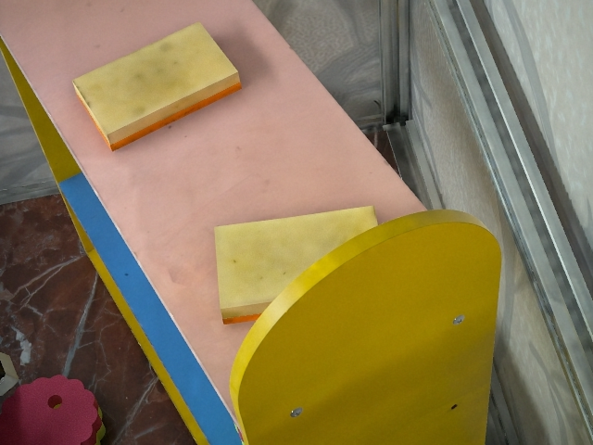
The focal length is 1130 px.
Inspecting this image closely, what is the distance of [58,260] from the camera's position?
1.338m

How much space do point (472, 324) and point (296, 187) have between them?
0.167 metres

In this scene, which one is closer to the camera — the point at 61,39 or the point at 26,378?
the point at 61,39

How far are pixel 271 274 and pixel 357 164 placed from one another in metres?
0.128

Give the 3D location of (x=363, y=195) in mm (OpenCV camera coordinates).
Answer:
(50, -20, 842)

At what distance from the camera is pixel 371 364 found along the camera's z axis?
0.755 meters

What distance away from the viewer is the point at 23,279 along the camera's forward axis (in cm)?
132.6

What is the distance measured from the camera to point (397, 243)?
0.662 m

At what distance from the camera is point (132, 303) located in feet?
3.673

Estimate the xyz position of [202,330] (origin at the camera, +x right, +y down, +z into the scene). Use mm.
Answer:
(-65, 75, 786)

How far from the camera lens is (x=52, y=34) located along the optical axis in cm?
97.1

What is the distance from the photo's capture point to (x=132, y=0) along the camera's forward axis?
0.988m

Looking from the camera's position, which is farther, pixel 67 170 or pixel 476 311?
pixel 67 170

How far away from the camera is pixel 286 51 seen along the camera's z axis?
0.936m

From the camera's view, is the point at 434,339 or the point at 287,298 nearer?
the point at 287,298

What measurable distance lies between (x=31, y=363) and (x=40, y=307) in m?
0.074

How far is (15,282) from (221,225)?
0.564 metres
